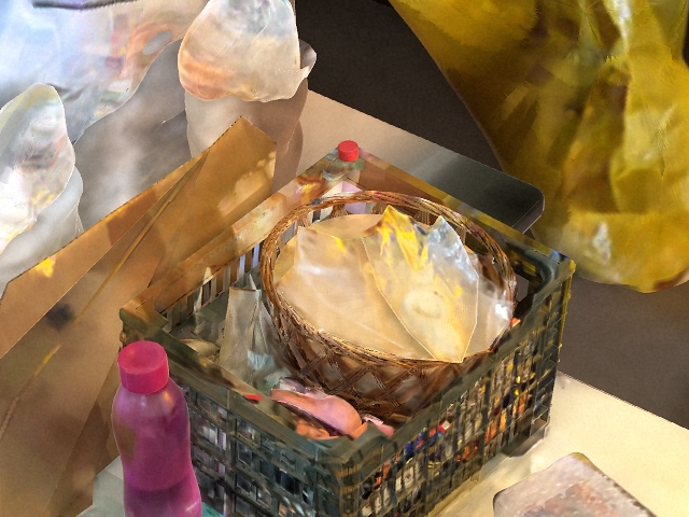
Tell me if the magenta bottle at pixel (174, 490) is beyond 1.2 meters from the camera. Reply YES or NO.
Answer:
YES
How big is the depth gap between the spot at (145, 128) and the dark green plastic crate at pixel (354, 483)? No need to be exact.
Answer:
0.6 meters
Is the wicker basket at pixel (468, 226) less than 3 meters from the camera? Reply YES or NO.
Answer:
YES
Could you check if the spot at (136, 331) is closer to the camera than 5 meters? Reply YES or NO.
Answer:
YES
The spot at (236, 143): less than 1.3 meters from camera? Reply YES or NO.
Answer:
NO
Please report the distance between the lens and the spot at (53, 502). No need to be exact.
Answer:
2.3 meters
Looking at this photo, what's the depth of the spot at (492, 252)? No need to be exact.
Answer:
2.3 meters
